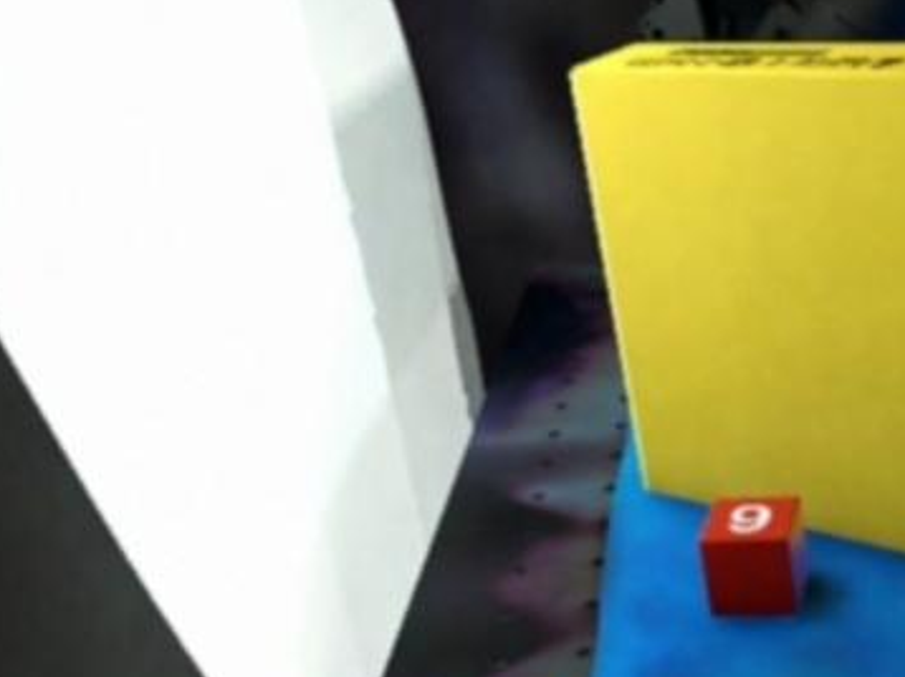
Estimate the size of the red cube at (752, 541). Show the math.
Actual span ≈ 4.1 cm
Endpoints: (751, 497), (755, 616)
Apparent span = √((755 − 751)² + (616 − 497)²) = 119 px
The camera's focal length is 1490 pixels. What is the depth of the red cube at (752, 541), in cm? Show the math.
Depth = focal length × actual span ÷ apparent span = 1490 × 4.1 ÷ 119 = 51.3 cm
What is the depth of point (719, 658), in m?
0.479
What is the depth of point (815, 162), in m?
0.470
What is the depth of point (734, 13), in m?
0.695
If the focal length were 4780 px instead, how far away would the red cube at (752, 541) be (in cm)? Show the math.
Depth = focal length × actual span ÷ apparent span = 4780 × 4.1 ÷ 119 = 164.7 cm
